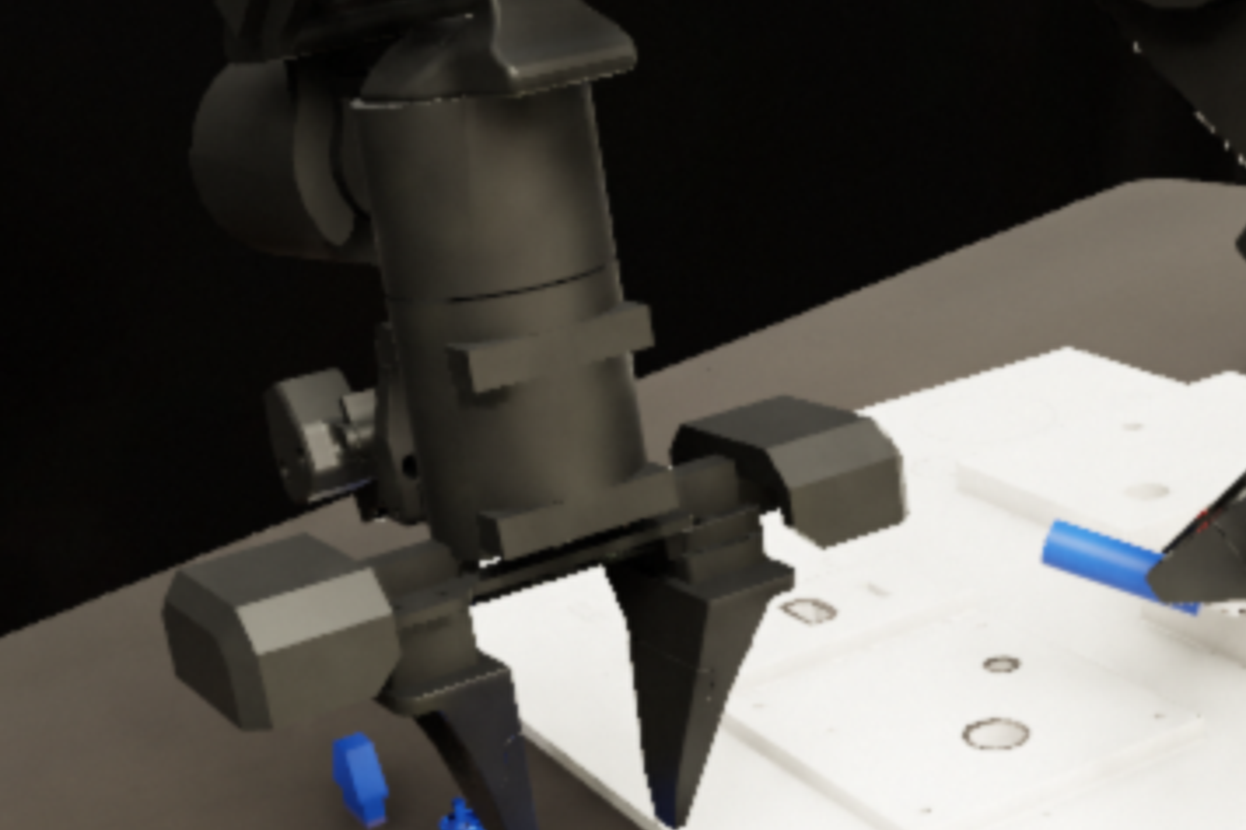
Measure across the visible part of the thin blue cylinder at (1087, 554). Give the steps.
True size ≈ 3.2 cm
Opposite edges: (1043, 539), (1146, 574)
Apparent size = √((1146 − 1043)² + (574 − 539)²) = 109 px
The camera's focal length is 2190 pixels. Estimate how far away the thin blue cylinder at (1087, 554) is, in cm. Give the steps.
Distance = focal length × true size / apparent size = 2190 × 3.2 / 109 = 64.3 cm
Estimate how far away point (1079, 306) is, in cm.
113.2
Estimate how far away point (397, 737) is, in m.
0.755
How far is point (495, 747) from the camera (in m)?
0.532
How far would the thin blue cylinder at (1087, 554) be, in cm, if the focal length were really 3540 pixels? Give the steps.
Distance = focal length × true size / apparent size = 3540 × 3.2 / 109 = 103.9 cm
